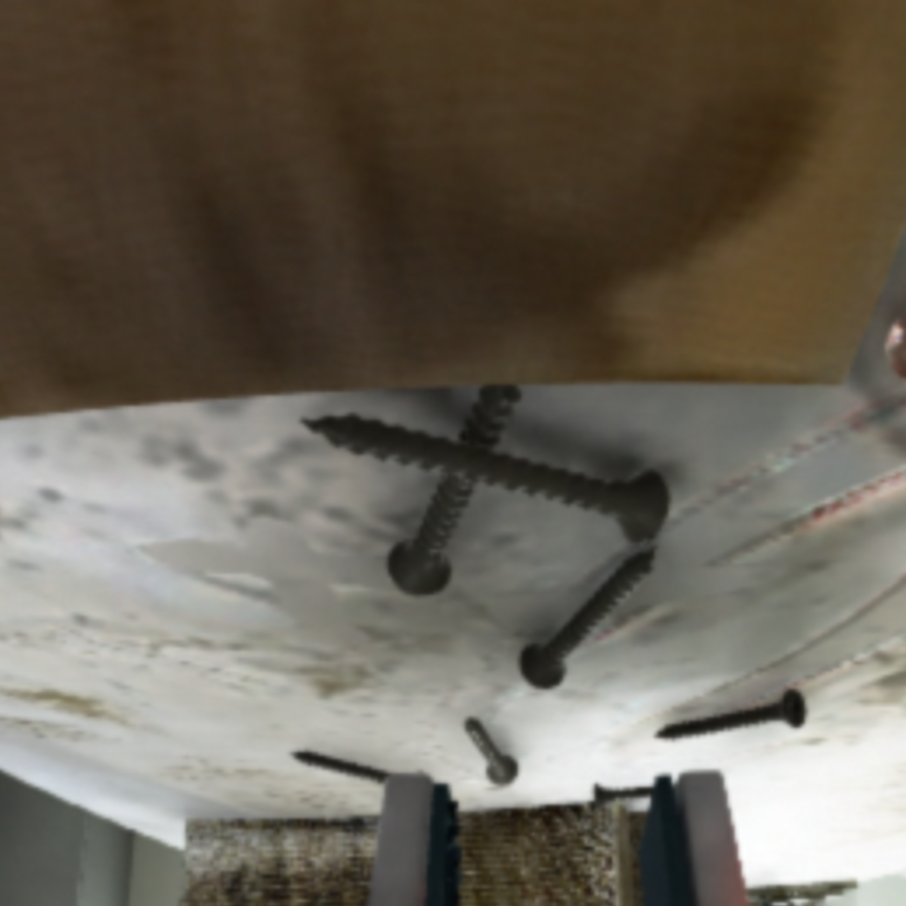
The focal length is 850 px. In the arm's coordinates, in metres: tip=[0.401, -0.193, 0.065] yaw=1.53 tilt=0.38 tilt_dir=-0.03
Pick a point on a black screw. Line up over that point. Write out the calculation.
Black screw: pixel (624, 501)
Spot straight below the gripper: (550, 612)
Offset right in the image: about 0.005 m
Offset up in the image: about 0.042 m
Image right, in the arm's axes = (cos(yaw), sin(yaw)) = (cos(1.53), sin(1.53)) = (0.041, 0.999)
Image up, in the arm's axes = (-sin(yaw), cos(yaw)) = (-0.999, 0.041)
Move = offset right * image right + offset up * image up = 0.005 * (0.041, 0.999) + 0.042 * (-0.999, 0.041) = (-0.042, 0.007) m
Target = tip + move = (0.401, -0.193) + (-0.042, 0.007) = (0.359, -0.186) m
Length of the move = sqrt((-0.042)^2 + 0.007^2) = 0.043 m
Already lined up (within 0.02 m)? 0.043 >= 0.02, so no
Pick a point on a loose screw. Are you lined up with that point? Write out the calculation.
Loose screw: pixel (540, 659)
Spot straight below the gripper: (550, 612)
Offset right in the image: about -0.002 m
Offset up in the image: about -0.007 m
Image right, in the arm's axes = (cos(yaw), sin(yaw)) = (cos(1.53), sin(1.53)) = (0.041, 0.999)
Image up, in the arm's axes = (-sin(yaw), cos(yaw)) = (-0.999, 0.041)
Move = offset right * image right + offset up * image up = -0.002 * (0.041, 0.999) + (-0.007) * (-0.999, 0.041) = (0.007, -0.002) m
Target = tip + move = (0.401, -0.193) + (0.007, -0.002) = (0.408, -0.195) m
Length of the move = sqrt(0.007^2 + (-0.002)^2) = 0.007 m
Lined up (within 0.02 m)? 0.007 < 0.02, so yes
